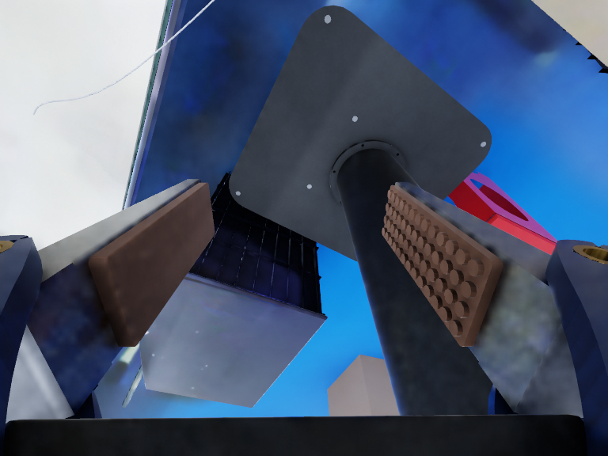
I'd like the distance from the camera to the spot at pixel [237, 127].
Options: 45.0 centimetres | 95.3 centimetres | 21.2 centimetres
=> 95.3 centimetres
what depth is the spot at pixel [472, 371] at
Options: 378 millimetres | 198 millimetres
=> 198 millimetres
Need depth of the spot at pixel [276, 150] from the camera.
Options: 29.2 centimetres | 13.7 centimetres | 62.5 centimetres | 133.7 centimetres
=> 62.5 centimetres
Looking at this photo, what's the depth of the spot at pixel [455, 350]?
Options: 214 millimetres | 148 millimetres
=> 214 millimetres
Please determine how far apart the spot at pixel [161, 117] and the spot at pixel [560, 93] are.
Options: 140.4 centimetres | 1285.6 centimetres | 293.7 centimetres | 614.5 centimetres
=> 140.4 centimetres
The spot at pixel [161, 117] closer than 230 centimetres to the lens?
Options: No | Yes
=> Yes
